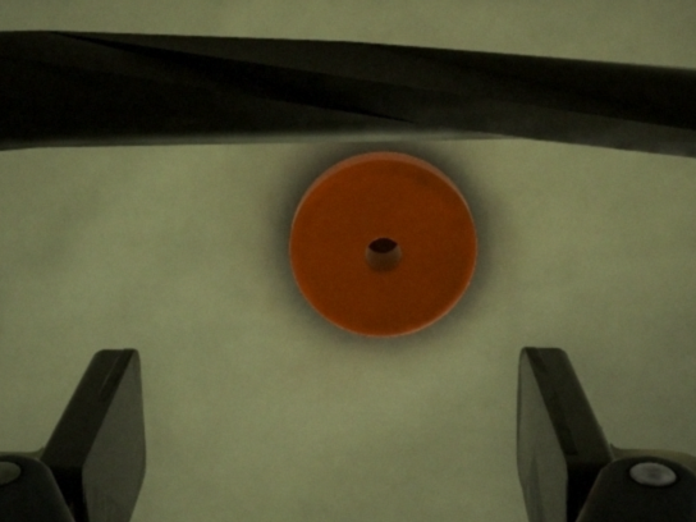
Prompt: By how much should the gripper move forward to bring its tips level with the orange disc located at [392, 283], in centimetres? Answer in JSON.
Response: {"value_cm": 5}

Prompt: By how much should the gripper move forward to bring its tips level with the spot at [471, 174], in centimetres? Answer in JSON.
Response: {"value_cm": 6}

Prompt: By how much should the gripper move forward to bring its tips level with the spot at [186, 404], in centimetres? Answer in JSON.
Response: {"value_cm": 7}

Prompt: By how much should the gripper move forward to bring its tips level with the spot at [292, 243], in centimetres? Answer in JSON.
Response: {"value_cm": 5}

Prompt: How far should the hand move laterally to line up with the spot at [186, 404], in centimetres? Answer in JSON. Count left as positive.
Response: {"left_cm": 3}

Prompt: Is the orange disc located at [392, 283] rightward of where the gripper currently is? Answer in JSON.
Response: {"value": true}

